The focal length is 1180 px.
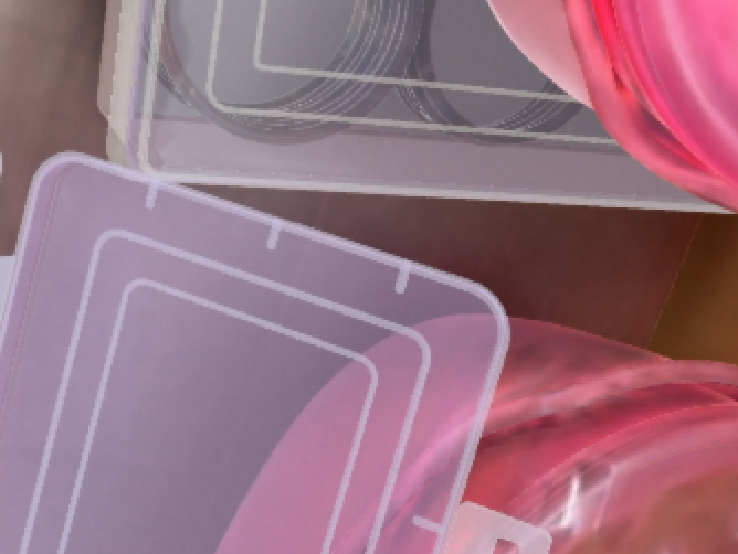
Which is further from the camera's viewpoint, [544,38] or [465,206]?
[465,206]

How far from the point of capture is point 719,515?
266 mm

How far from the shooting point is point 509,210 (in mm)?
363

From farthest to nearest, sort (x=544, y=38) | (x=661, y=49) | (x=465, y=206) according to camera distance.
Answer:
1. (x=465, y=206)
2. (x=544, y=38)
3. (x=661, y=49)

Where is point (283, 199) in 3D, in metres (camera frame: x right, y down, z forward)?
(-0.024, -0.022, 0.332)

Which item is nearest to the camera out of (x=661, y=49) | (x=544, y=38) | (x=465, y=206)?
(x=661, y=49)

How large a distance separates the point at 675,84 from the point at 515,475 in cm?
9.6

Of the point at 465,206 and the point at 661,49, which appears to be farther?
the point at 465,206

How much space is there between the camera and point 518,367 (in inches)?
11.26

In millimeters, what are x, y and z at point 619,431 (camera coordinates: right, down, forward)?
(53, 32, 252)

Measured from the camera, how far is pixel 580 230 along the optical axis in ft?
1.234

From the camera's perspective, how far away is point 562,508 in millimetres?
246

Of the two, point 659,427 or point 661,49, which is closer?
point 661,49

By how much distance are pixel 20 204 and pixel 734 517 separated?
0.189m

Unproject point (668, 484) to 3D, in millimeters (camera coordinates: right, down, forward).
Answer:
(64, 45, 258)

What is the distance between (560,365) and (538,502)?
4.9 centimetres

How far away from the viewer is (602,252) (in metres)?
0.382

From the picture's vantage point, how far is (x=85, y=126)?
30.2 centimetres

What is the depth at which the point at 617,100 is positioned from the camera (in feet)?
0.707

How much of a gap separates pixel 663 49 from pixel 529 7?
0.045 meters

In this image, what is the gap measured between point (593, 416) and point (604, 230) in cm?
12.5

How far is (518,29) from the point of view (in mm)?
255

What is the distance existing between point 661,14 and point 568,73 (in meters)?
0.045
